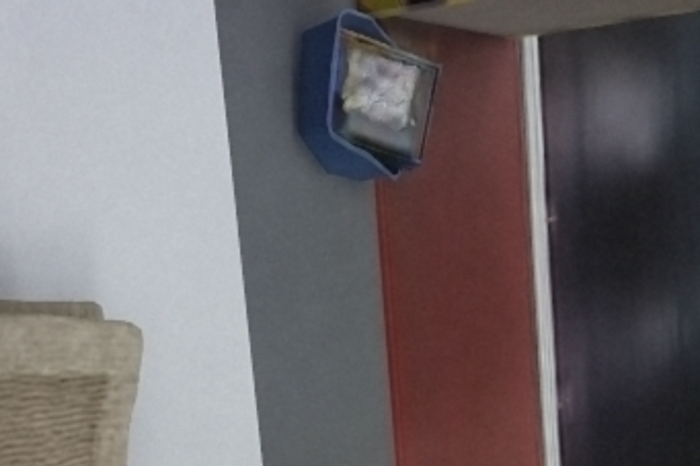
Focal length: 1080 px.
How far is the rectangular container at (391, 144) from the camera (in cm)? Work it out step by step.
Physical span ≈ 19.8 cm
Edges: (370, 153), (391, 45)
Apparent span = sqrt((391 - 370)^2 + (153 - 45)^2) = 110 px
Depth = focal length * physical span / apparent span = 1080 * 19.8 / 110 = 194.4 cm
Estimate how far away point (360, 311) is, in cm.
204.3
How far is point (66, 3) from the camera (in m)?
0.305
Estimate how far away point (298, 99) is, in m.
1.858
